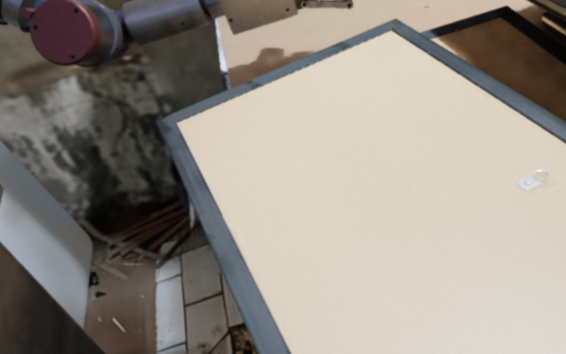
1. What is the distance between the camera and the point at (x=360, y=90)?
515 mm
2. Distance of the point at (x=350, y=258) relative to the point at (x=536, y=222)?
135 mm
3. How far is the point at (x=360, y=90) away from the point at (x=107, y=32)?
274 mm
4. For this image, is the camera closer to the point at (x=179, y=113) or not, when compared with the point at (x=255, y=303)?
no
5. Estimate the distance between the camera and the point at (x=107, y=32).
537 mm
6. Estimate how far the point at (x=333, y=109) lies from the point at (x=255, y=303) in the physical scene.
222 mm
7. From this vantage point, how far off is the point at (x=333, y=109)?
502 mm
